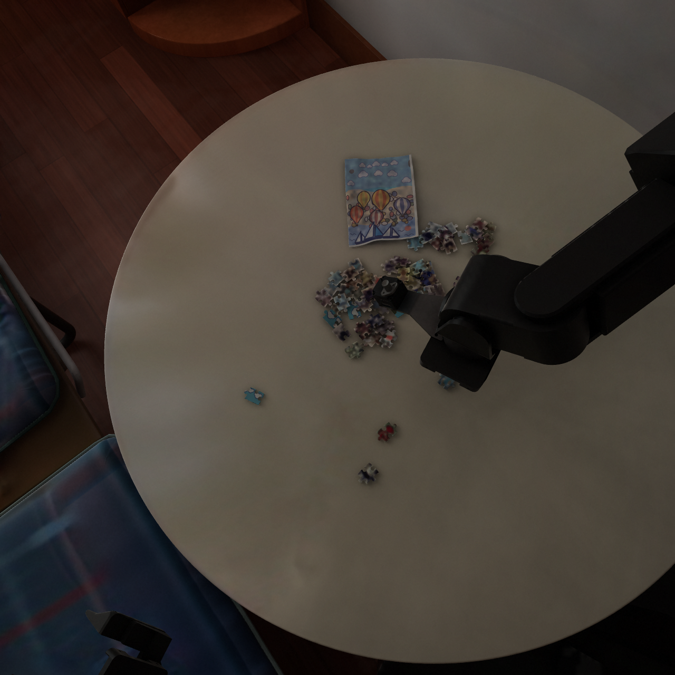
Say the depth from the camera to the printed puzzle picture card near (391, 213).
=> 31.1in.
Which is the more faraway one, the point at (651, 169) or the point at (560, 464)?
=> The point at (560, 464).
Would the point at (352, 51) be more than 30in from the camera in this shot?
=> Yes.
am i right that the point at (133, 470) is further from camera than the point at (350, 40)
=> No.
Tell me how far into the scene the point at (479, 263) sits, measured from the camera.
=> 19.6in.
